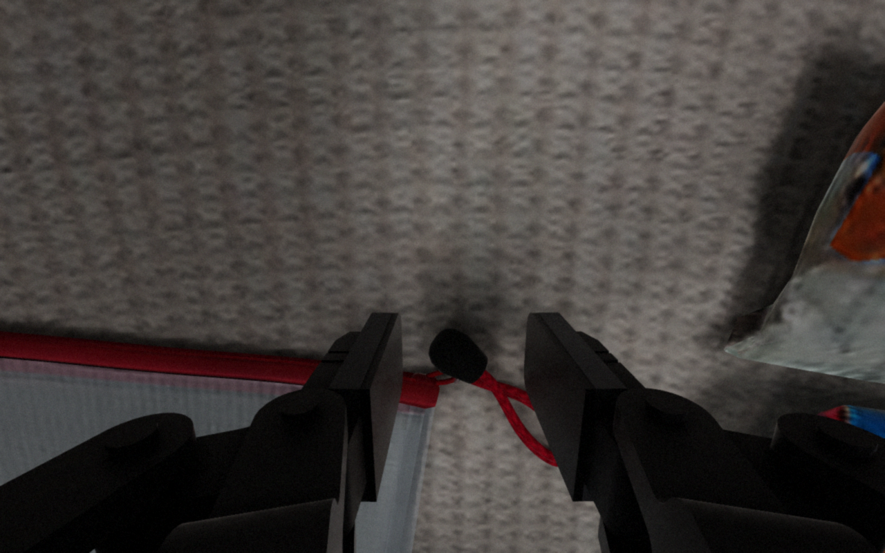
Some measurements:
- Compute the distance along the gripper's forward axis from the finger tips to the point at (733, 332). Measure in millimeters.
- 21 millimeters
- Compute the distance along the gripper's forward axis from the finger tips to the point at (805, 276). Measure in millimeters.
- 14 millimeters
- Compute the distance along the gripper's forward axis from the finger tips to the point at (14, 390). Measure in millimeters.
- 19 millimeters
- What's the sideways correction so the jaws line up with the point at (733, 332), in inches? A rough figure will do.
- right: 3 inches
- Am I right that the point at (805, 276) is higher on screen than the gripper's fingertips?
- yes
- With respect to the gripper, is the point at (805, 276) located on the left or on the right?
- right
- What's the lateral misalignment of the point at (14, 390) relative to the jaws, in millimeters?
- left: 139 millimeters
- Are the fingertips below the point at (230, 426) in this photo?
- no
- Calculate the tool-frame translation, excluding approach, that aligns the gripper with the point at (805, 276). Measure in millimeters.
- right: 93 millimeters, up: 17 millimeters
